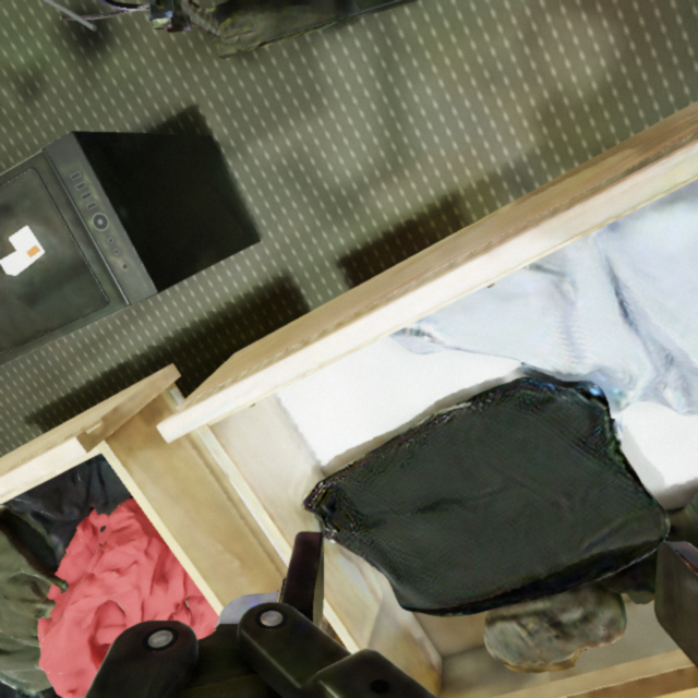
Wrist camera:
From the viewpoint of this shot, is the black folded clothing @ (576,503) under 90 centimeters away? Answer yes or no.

yes

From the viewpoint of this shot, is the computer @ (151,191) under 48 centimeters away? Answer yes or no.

no

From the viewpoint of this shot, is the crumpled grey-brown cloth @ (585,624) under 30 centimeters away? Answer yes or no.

no

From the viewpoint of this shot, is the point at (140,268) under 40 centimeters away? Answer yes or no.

no

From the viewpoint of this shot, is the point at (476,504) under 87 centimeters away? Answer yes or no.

yes

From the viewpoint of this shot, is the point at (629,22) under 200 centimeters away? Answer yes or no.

yes

